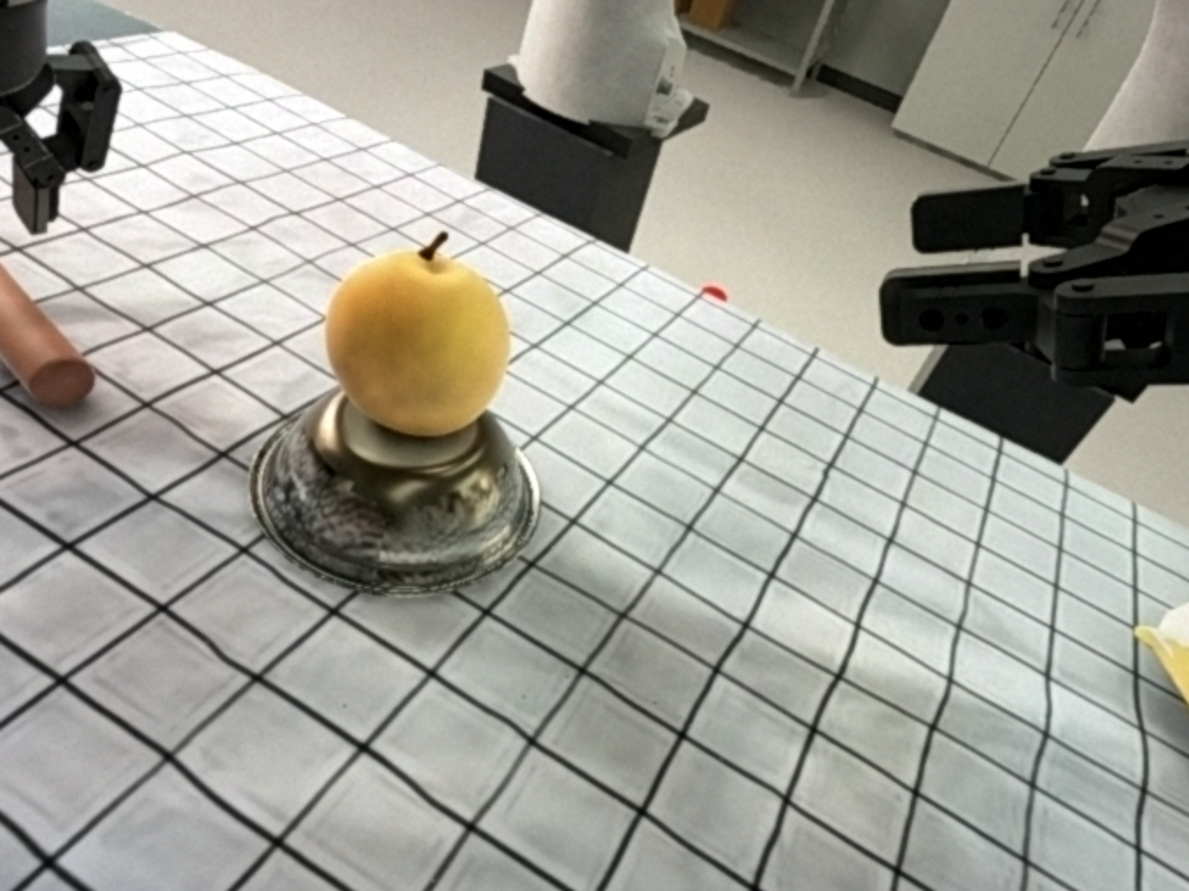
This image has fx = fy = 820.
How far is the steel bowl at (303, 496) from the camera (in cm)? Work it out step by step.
Actual size ~ 13.3 cm
Opposite edges: (248, 475), (539, 517)
Apparent size = sqrt((539 - 248)**2 + (517 - 475)**2) = 294 px
Depth = focal length * actual size / apparent size = 820 * 13.3 / 294 = 37.1 cm
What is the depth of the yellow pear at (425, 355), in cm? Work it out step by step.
Actual size ~ 7.5 cm
Opposite edges: (377, 257), (461, 427)
Apparent size = sqrt((461 - 377)**2 + (427 - 257)**2) = 190 px
Depth = focal length * actual size / apparent size = 820 * 7.5 / 190 = 32.4 cm
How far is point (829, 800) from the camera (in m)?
0.329
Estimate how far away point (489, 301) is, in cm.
33.5
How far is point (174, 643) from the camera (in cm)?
30.3
